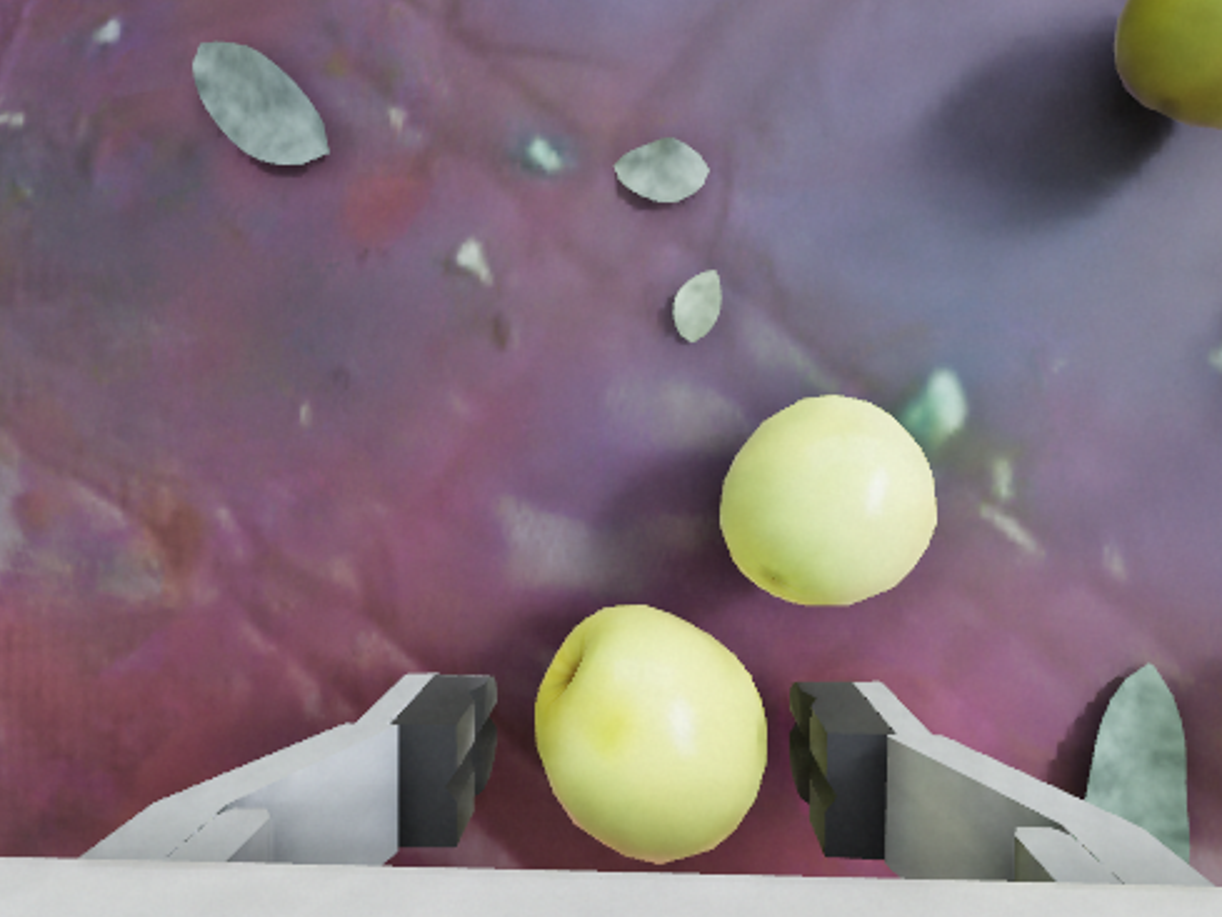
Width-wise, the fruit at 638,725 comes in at four centimetres.
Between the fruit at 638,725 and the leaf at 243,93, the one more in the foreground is the fruit.
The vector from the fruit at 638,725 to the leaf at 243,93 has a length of fifteen centimetres.
